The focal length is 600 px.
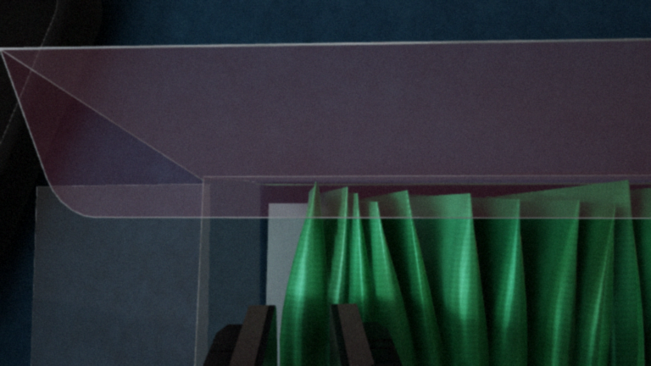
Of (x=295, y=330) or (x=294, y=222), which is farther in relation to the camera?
(x=294, y=222)

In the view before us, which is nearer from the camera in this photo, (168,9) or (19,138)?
(19,138)

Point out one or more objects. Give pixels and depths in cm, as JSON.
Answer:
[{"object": "green tea sachet", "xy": [298, 345], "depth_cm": 16.0}]

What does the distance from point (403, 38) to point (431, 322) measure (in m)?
0.132

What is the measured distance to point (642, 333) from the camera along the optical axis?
16.1 centimetres

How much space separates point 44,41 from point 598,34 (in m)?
0.220

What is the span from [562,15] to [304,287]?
16.6 cm

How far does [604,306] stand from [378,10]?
150 millimetres

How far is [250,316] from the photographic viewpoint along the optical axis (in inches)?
5.62

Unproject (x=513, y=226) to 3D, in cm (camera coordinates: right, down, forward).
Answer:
(5.1, 1.2, 16.2)

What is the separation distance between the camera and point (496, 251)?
0.548 feet

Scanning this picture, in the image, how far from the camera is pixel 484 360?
161 millimetres

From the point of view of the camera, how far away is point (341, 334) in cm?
13.3

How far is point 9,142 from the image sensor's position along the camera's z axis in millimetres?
226

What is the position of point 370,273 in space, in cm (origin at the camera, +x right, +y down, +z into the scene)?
(1.2, 2.5, 16.5)

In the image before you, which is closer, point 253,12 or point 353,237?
point 353,237

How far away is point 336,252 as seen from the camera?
0.537 ft

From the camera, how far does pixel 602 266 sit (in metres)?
0.158
